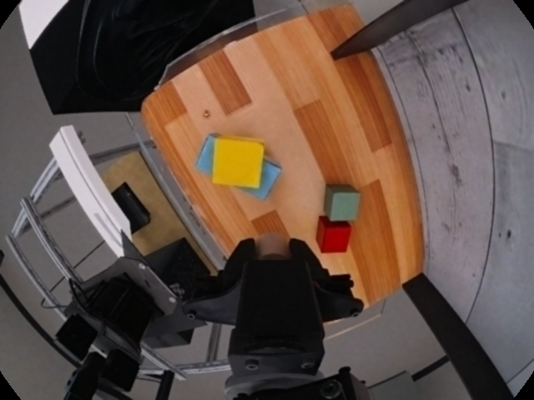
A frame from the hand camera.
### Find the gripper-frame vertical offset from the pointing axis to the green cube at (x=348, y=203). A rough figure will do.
up 0.02 m

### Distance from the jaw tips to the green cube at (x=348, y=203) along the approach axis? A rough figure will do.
0.05 m

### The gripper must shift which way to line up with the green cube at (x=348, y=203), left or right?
right

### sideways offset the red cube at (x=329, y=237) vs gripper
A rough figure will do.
right 0.06 m

